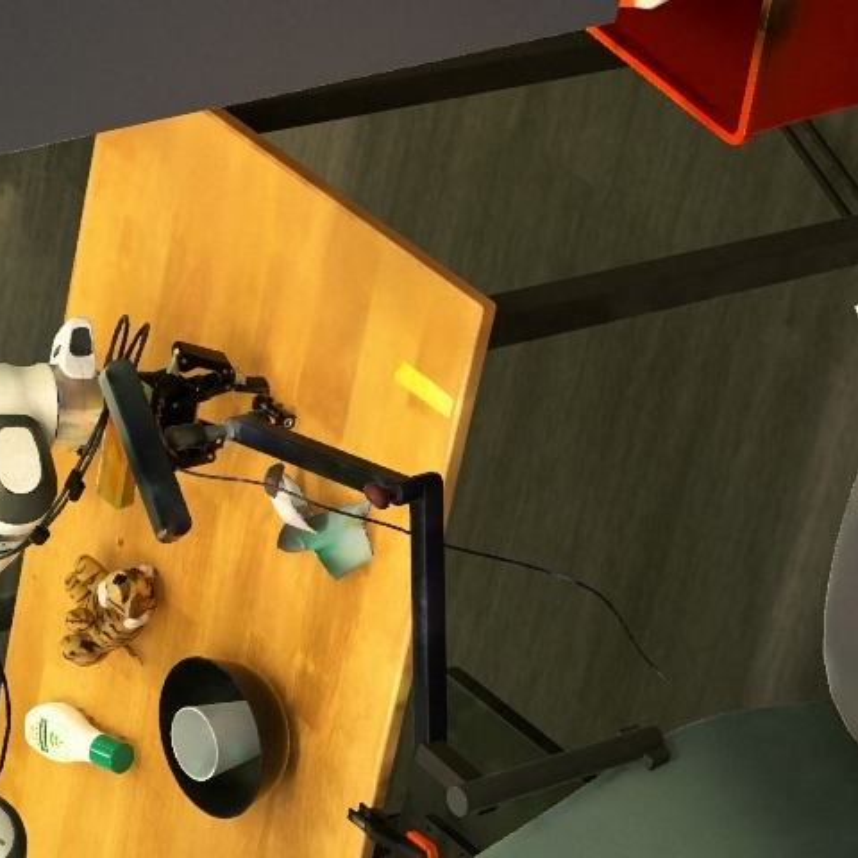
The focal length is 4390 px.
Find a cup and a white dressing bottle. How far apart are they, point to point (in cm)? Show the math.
Cup: pixel (199, 730), depth ≈ 454.5 cm
White dressing bottle: pixel (54, 721), depth ≈ 478.0 cm
Difference in the image plane ≈ 16.4 cm
Depth difference = 478.0 - 454.5 = 23.5 cm
Total distance = √(difference in the image plane² + depth difference²) = √(16.4² + 23.5²) = 28.7 cm
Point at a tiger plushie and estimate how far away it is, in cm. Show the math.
Location: (124, 599)
Opposite edges: (75, 609), (150, 617)
Size in pixels = √((150 - 75)² + (617 - 609)²) = 75 px
Actual size ≈ 8.1 cm
Distance from the camera = focal length · actual size / size in pixels = 4390 · 8.1 / 75 = 474.1 cm
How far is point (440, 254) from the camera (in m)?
5.348
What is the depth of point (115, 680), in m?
4.746
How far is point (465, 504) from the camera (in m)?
5.398
